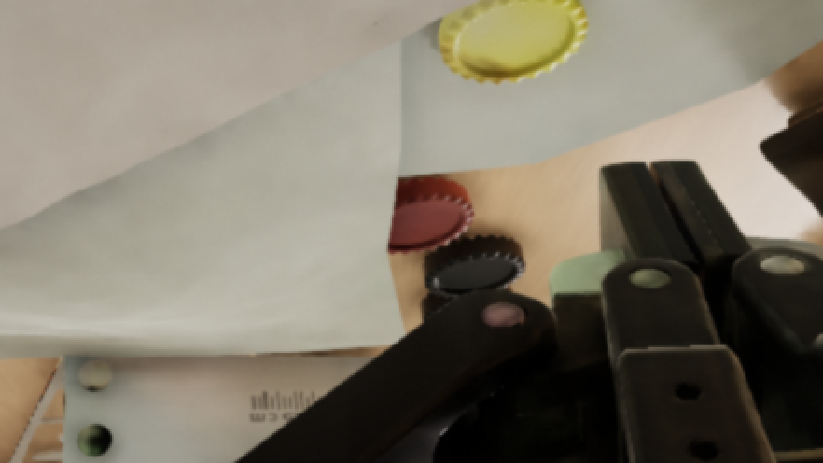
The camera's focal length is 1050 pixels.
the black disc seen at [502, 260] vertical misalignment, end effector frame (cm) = down: 7.4
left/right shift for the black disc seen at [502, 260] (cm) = left: 1.3
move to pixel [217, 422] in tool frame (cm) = left: 10.6 / down: 13.4 / forward: 13.4
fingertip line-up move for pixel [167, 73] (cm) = left: 8.0 / up: 2.1
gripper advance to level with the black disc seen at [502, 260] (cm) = 13.1
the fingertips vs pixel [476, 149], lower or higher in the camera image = lower
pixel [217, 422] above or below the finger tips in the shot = below
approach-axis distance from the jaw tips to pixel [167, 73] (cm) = 1.4
